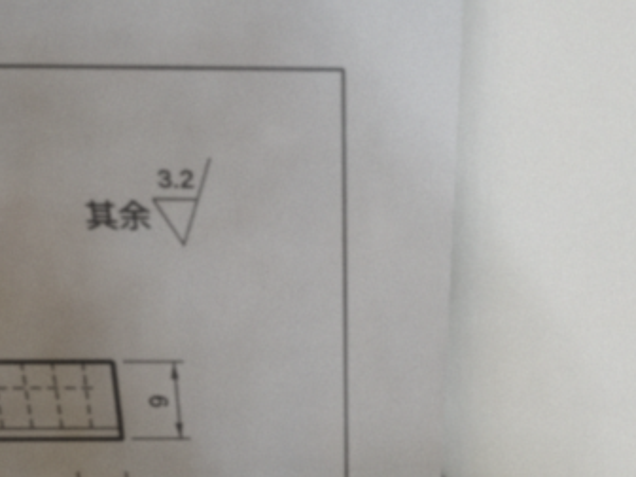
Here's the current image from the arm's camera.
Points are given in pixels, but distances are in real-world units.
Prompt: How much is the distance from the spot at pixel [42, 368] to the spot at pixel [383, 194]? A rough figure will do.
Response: around 4 centimetres

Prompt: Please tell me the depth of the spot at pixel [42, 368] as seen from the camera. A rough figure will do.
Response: around 9 centimetres

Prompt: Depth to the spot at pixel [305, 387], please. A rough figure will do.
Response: around 9 centimetres

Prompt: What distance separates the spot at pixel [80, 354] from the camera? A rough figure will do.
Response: around 9 centimetres

